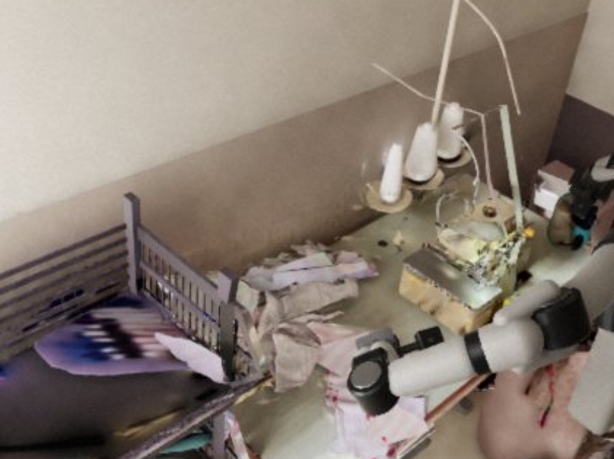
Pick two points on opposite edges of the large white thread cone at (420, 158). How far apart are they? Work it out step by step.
Actual size ≈ 14.5 cm
Opposite edges: (420, 125), (420, 182)
Size in pixels = 182 − 125 = 57 px
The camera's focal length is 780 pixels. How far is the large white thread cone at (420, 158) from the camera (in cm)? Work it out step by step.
Depth = focal length × actual size ÷ size in pixels = 780 × 14.5 ÷ 57 = 198.4 cm
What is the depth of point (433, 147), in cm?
194.3
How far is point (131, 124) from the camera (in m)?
1.361
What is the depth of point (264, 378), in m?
1.255
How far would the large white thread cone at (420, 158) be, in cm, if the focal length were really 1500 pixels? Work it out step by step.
Depth = focal length × actual size ÷ size in pixels = 1500 × 14.5 ÷ 57 = 381.6 cm
